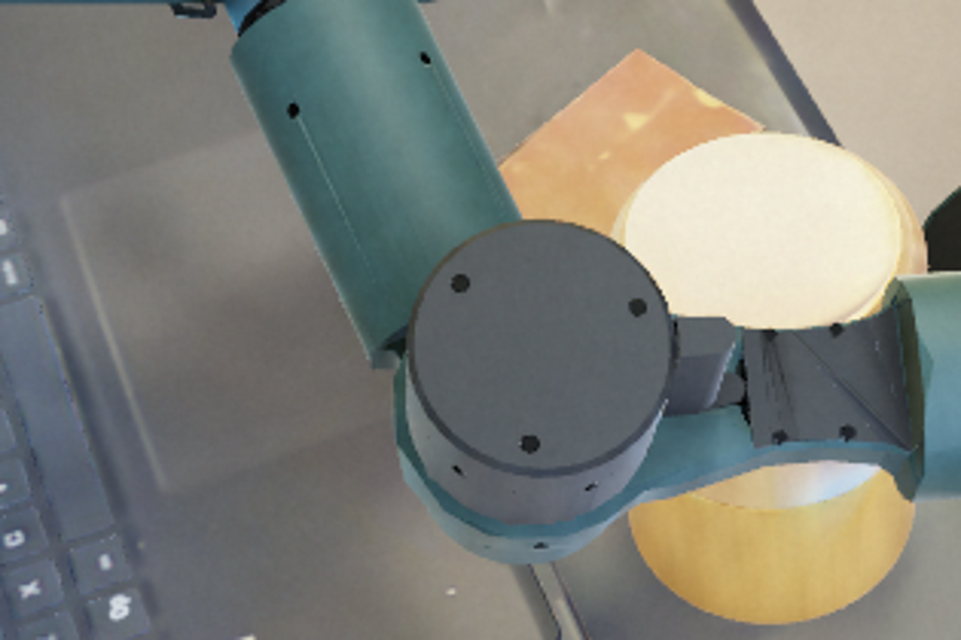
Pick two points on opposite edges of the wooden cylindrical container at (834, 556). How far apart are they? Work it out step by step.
Physical size: about 7.6 cm
Edge pixels: (650, 569), (908, 537)
Size in pixels = sqrt((908 - 650)^2 + (569 - 537)^2) = 260 px
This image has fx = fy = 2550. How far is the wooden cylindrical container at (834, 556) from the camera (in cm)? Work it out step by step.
Depth = focal length * physical size / size in pixels = 2550 * 7.6 / 260 = 74.5 cm
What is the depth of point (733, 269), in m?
0.662
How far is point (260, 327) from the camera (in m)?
0.776
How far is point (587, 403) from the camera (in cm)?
50.4
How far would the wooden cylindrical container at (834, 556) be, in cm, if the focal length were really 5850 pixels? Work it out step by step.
Depth = focal length * physical size / size in pixels = 5850 * 7.6 / 260 = 171.0 cm
